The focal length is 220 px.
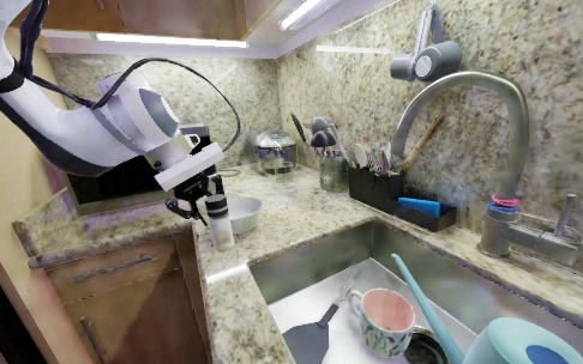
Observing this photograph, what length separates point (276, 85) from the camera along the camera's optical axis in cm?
132.8

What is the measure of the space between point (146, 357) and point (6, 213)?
0.634 metres

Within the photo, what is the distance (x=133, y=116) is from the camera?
34.4cm

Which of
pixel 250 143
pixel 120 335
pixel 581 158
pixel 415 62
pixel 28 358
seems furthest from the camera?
pixel 250 143

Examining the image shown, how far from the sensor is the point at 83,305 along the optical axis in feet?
2.258

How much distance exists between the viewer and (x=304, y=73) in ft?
3.464

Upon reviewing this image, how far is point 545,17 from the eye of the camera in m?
0.364

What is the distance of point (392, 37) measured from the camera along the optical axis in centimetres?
61.6

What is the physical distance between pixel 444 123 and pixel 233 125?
40.73 inches

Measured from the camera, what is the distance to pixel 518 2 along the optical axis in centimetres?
38.7

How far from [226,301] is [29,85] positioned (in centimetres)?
40.7

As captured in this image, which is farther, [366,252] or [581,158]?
[366,252]

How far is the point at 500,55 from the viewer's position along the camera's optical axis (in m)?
0.423

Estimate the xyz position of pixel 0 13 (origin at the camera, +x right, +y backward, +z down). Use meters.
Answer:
(-0.278, -0.223, -0.162)

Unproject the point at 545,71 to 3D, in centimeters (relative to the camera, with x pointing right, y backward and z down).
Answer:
(43.9, -37.6, -19.2)

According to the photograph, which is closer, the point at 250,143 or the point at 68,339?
the point at 68,339

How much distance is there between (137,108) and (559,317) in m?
0.718
